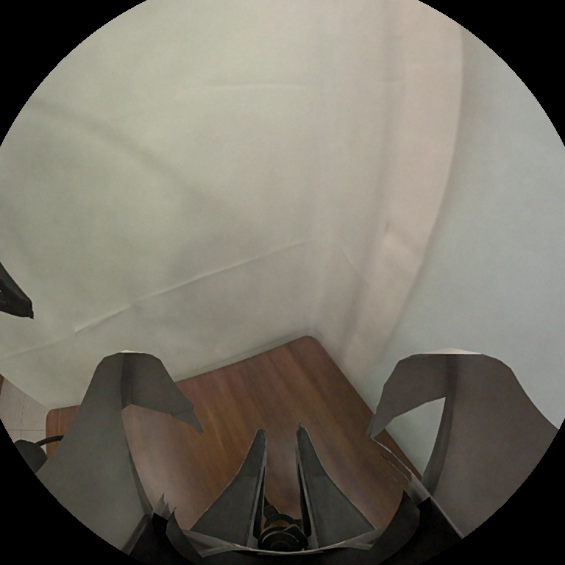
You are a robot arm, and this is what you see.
Which of these two is further from the camera: the point at (435, 464), the point at (156, 419)? Answer in JSON.
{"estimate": "point at (156, 419)"}
Work out how far the point at (406, 367) is from the camera's viewpoint. (Unit: cm) Answer in JSON.
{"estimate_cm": 1.4}
What depth does the camera see the point at (285, 435) at? (Unit: cm) Answer in JSON.
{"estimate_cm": 23.4}
Tell me: the point at (283, 487) or the point at (354, 403), which is nearer the camera? Answer in JSON.
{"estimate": "point at (283, 487)"}
